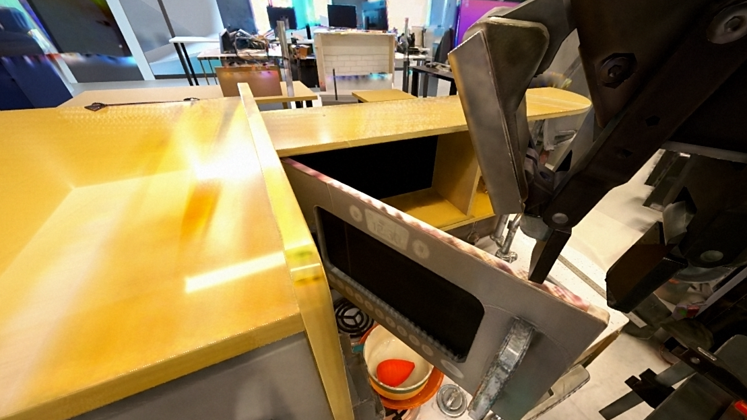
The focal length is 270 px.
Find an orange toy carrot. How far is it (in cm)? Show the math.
Position in the image: (391, 377)
Edges: (376, 368), (409, 376)
Apparent span = √((409 − 376)² + (376 − 368)²) = 34 px
Physical span ≈ 6.1 cm
Distance from the camera = focal length × physical span ÷ apparent span = 270 × 6.1 ÷ 34 = 48.4 cm
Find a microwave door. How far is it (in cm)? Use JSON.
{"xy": [550, 328], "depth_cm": 16.3}
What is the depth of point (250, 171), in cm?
18.8
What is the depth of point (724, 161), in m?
0.075
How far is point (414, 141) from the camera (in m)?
0.501
